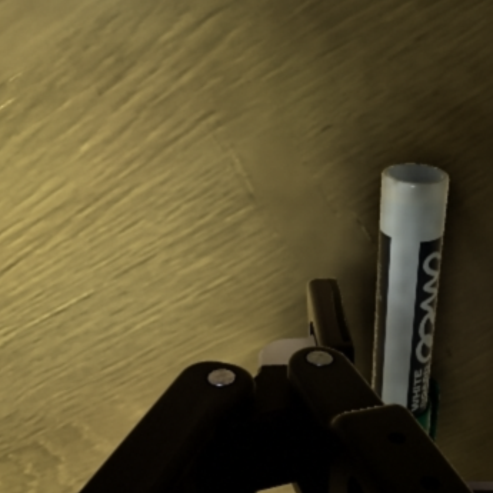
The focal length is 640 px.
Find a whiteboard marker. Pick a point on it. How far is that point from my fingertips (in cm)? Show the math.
Where the fingertips would meet: pixel (420, 309), depth ~ 16.6 cm
Whiteboard marker: pixel (412, 243), depth ~ 17.4 cm
Forward = object depth - fingertip depth = 17.4 - 16.6 = 0.8 cm
Right of the fingertips ~ 0.0 cm
Down from the fingertips ~ -1.6 cm
Distance = sqrt(forward**2 + right**2 + down**2) = sqrt(0.8**2 + 0.0**2 + (-1.6)**2) = 1.8 cm
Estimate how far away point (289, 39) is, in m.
0.17
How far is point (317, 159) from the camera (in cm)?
18.5
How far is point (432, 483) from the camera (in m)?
0.08
